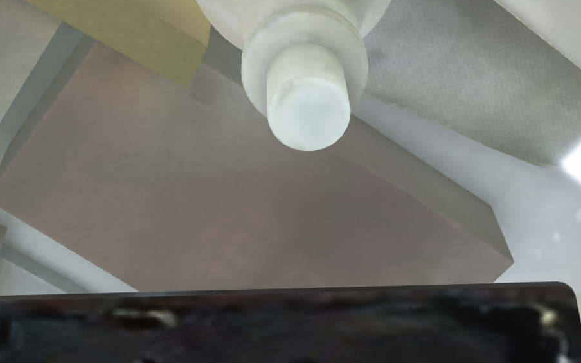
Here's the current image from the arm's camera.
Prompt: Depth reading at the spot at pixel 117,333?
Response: 0.100 m

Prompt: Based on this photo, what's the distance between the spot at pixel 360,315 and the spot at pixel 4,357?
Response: 0.039 m

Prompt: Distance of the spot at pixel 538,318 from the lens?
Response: 0.100 m

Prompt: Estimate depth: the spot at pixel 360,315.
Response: 0.099 m

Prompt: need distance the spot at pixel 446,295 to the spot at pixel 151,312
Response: 0.031 m

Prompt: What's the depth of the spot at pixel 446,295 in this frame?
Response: 0.098 m

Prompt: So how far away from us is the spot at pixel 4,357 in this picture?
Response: 0.101 m

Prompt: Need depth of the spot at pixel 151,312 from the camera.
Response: 0.098 m

